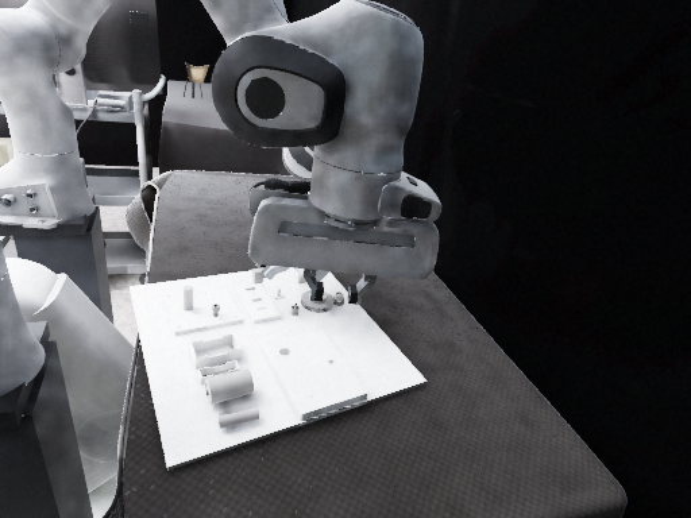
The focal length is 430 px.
The grey thin rod located at (235, 418) lies at roughly 54 cm from the camera.
In the depth comparison of the point at (35, 215) and the point at (300, 456), the closer one is the point at (300, 456).
The direct distance between the point at (205, 483) and the grey thin rod located at (235, 418) works out to 8 cm.
